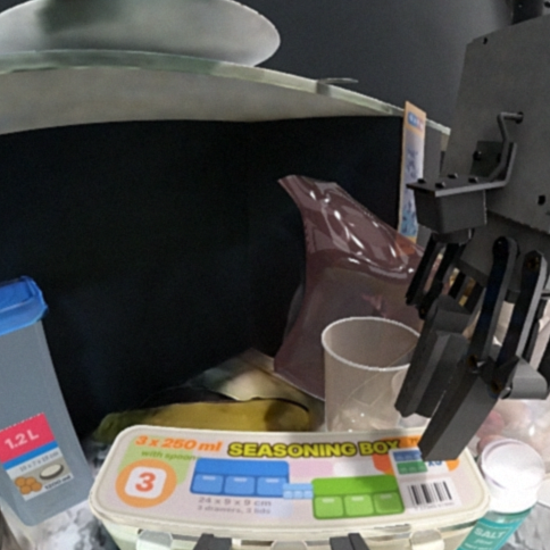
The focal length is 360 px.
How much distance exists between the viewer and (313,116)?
35.3 centimetres

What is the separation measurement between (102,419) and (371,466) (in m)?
0.296

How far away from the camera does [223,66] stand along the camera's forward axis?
0.533 ft

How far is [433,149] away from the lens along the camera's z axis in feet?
1.186

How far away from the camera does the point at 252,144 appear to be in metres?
0.421

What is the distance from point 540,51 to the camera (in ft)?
0.329

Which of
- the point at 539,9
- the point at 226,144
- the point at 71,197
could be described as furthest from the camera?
the point at 226,144

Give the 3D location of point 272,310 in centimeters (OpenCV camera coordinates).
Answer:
(-0.4, 4.6, 46.8)

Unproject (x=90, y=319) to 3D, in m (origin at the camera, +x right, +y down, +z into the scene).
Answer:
(-0.185, 0.042, 0.330)

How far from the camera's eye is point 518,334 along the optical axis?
112mm

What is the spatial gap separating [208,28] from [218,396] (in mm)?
365

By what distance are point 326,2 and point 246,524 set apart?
65.9 cm

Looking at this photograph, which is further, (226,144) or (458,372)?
(226,144)

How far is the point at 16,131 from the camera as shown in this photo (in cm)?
23.4

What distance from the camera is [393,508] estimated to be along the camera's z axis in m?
0.169

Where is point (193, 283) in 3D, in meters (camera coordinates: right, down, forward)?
(-0.095, 0.009, 0.419)

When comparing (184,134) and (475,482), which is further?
(184,134)

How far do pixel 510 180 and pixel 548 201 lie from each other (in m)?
0.025

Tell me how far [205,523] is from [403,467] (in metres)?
0.127

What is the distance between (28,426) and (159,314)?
0.203 metres

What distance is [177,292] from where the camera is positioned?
0.405 m

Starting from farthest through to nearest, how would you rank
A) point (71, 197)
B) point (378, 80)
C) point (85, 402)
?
point (378, 80), point (85, 402), point (71, 197)

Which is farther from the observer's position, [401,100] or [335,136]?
[401,100]
